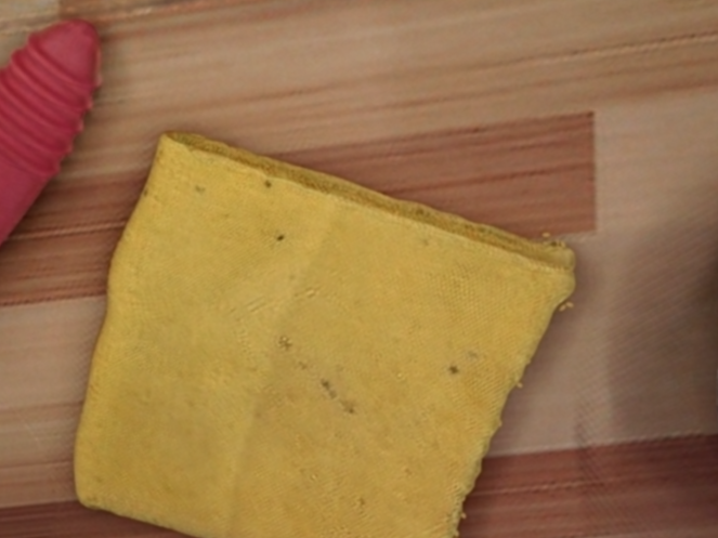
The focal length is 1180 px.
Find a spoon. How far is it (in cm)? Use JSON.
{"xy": [37, 112], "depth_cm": 26.1}
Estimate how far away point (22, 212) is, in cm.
27.2
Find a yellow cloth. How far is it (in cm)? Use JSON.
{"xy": [340, 326], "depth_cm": 28.3}
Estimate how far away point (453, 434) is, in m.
0.299
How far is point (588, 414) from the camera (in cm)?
30.6
